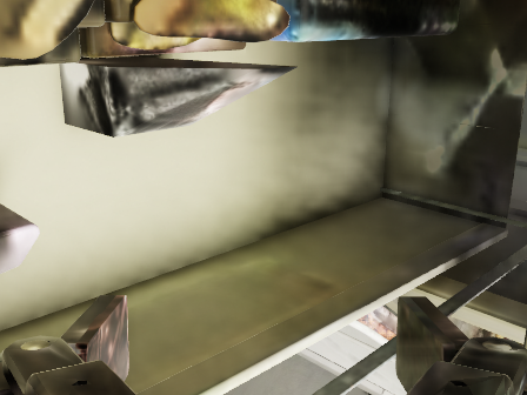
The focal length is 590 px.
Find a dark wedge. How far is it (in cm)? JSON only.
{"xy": [165, 87], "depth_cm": 36.7}
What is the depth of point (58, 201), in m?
0.435
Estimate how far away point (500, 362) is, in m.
0.103
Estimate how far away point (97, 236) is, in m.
0.465
